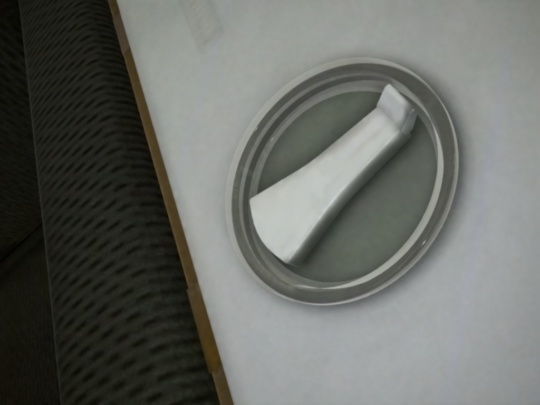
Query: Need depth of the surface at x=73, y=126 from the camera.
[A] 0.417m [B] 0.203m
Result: A
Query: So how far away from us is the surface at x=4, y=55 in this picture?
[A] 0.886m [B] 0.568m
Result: B
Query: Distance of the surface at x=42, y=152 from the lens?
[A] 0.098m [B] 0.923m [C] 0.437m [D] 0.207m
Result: C
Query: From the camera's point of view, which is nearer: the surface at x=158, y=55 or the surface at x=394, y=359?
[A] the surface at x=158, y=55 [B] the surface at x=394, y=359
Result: B
